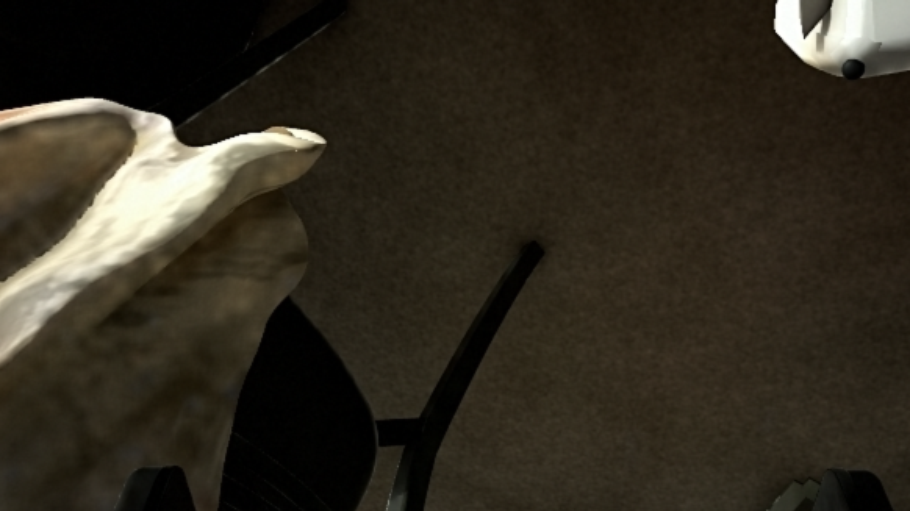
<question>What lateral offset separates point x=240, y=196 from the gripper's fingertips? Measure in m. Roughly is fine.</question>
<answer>left: 0.13 meters</answer>
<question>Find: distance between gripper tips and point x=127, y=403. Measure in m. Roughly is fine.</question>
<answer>0.33 meters</answer>
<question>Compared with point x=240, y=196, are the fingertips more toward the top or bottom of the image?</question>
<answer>bottom</answer>
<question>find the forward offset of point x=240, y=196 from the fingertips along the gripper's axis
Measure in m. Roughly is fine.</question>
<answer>0.31 meters</answer>
